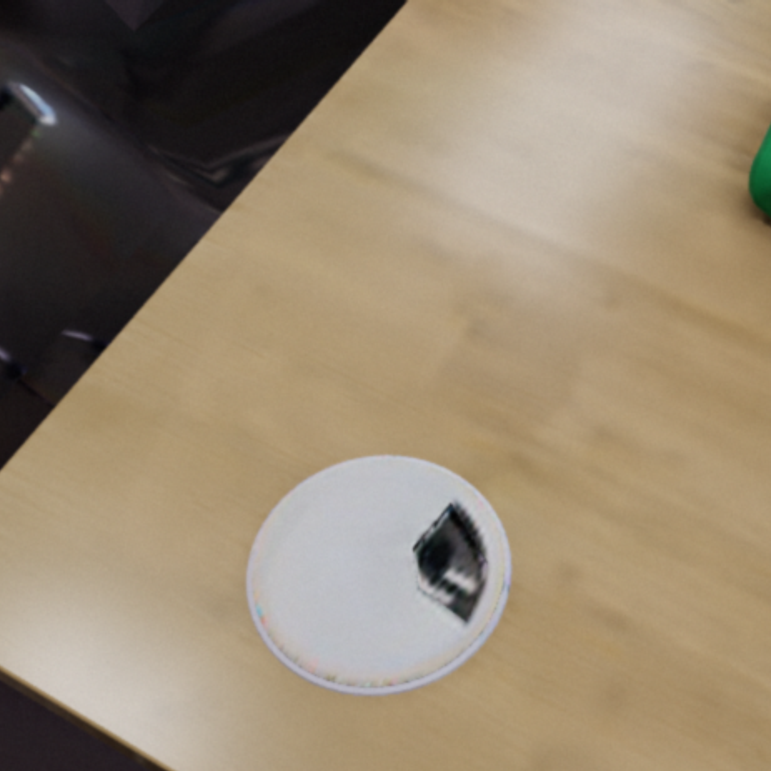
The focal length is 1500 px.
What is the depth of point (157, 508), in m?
0.546
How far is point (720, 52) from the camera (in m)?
0.654
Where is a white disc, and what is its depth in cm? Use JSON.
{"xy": [342, 608], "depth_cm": 52.4}
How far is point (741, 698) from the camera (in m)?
0.511
